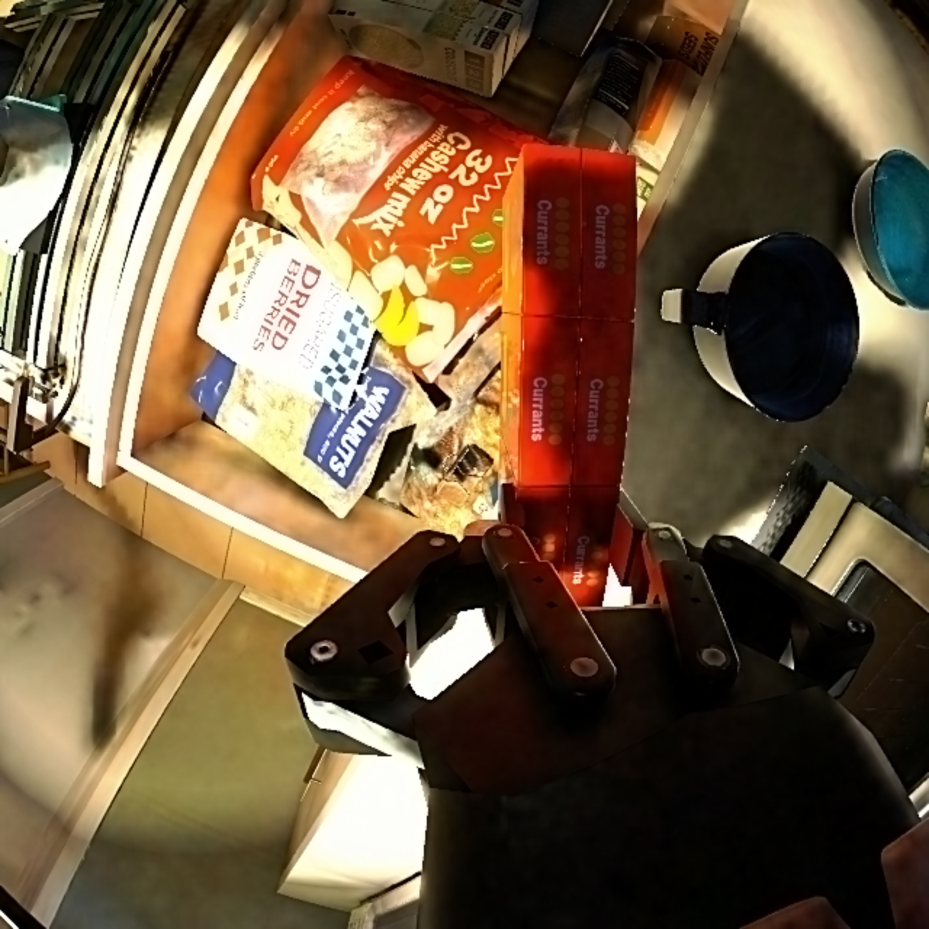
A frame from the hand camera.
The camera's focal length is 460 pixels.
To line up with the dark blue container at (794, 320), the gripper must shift right.
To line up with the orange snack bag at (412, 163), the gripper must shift left.
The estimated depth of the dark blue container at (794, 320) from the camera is 0.238 m.
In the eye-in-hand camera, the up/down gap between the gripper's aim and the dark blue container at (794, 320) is 0.082 m up.
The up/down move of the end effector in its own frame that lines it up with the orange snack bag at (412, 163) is 0.195 m up.
